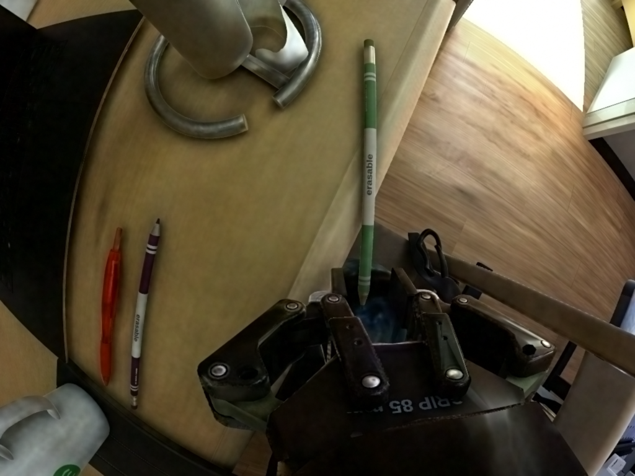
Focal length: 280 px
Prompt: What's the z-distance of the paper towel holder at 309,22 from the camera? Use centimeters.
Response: Around 15.2 centimetres

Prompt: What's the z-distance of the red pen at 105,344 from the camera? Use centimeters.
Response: Around 17.7 centimetres

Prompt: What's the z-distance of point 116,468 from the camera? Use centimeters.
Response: Around 19.4 centimetres

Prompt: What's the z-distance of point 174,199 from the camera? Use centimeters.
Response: Around 17.6 centimetres

